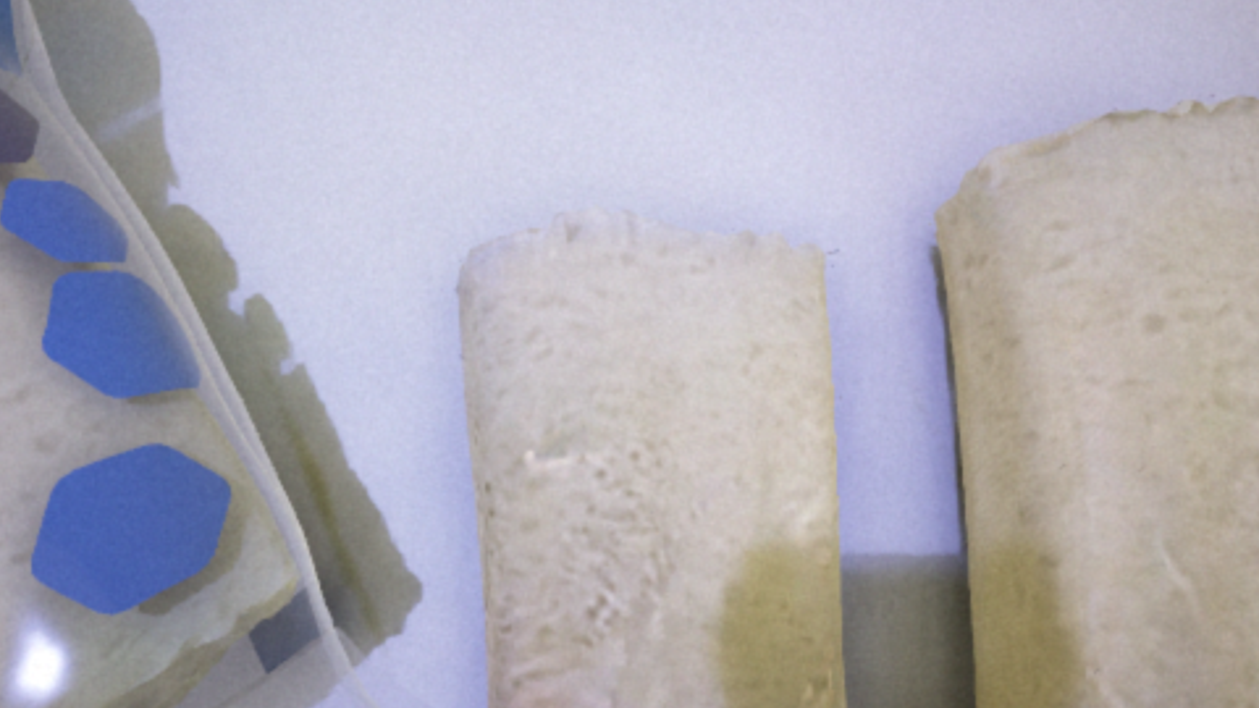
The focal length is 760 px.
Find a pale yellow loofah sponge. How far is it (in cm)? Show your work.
Position in the image: (719, 481)
Endpoints: (485, 618), (841, 603)
Apparent size = √((841 − 485)² + (618 − 603)²) = 356 px
True size ≈ 5.5 cm
Distance = focal length × true size / apparent size = 760 × 5.5 / 356 = 11.7 cm
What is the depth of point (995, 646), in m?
0.128
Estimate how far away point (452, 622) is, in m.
0.151
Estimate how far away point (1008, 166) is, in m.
0.125
